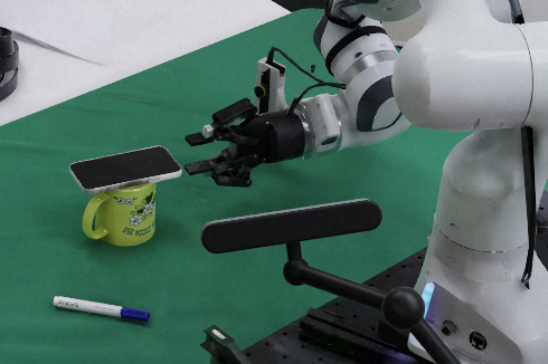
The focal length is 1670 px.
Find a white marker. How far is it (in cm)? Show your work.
Position in the image: (109, 309)
Edges: (53, 300), (119, 311)
Apparent span = √((119 − 53)² + (311 − 300)²) = 67 px
Physical span ≈ 9.1 cm
Distance = focal length × physical span ÷ apparent span = 1670 × 9.1 ÷ 67 = 226.8 cm
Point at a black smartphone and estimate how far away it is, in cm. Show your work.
Position in the image: (157, 163)
Edges: (75, 180), (175, 160)
Apparent span = √((175 − 75)² + (180 − 160)²) = 102 px
Physical span ≈ 14.9 cm
Distance = focal length × physical span ÷ apparent span = 1670 × 14.9 ÷ 102 = 244.0 cm
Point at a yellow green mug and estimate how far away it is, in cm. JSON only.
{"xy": [134, 216], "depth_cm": 234.3}
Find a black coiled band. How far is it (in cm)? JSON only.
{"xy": [2, 38], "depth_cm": 269.1}
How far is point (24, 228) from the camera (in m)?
2.40
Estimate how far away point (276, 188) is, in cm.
250.8
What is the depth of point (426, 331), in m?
1.52
